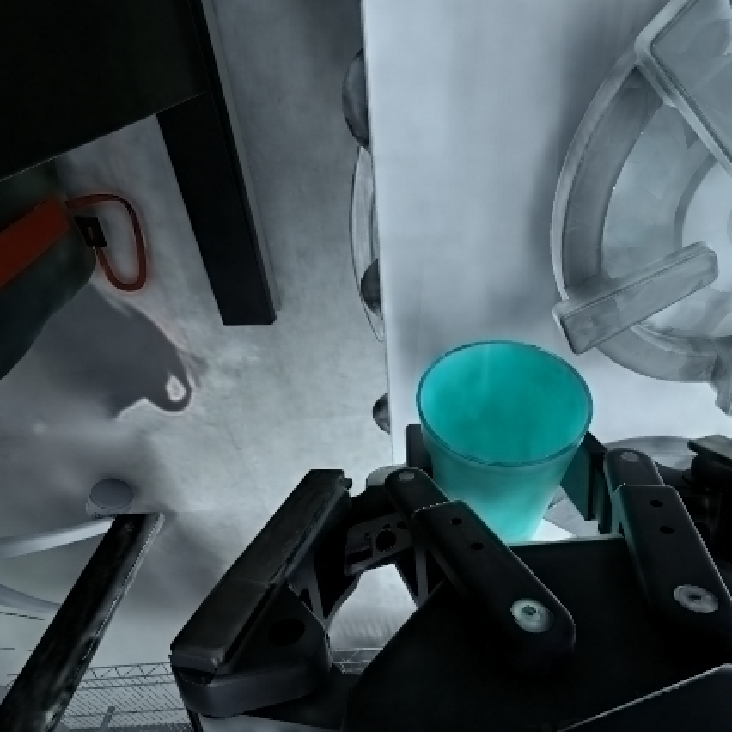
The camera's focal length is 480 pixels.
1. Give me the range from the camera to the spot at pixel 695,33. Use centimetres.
11.2 cm.
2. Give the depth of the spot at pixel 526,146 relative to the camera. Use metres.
0.152 m.
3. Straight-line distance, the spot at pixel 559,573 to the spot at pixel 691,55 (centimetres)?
12.1 cm.
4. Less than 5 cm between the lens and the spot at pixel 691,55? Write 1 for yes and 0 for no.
0
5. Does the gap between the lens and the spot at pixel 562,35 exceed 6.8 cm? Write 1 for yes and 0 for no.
1
